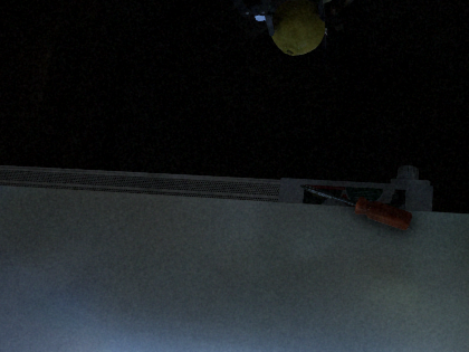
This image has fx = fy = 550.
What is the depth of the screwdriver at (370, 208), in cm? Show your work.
True size ≈ 18.9 cm
Edges: (300, 185), (410, 222)
Size in the image = sqrt((410 - 300)^2 + (222 - 185)^2) = 116 px
Distance = focal length * true size / size in the image = 550 * 18.9 / 116 = 89.6 cm
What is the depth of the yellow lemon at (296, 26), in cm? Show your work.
True size ≈ 6.6 cm
Edges: (284, 2), (309, 51)
Size in the image = sqrt((309 - 284)^2 + (51 - 2)^2) = 55 px
Distance = focal length * true size / size in the image = 550 * 6.6 / 55 = 66.0 cm
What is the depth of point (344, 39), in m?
1.427
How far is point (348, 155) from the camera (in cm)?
179.1
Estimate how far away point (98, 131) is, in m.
1.868
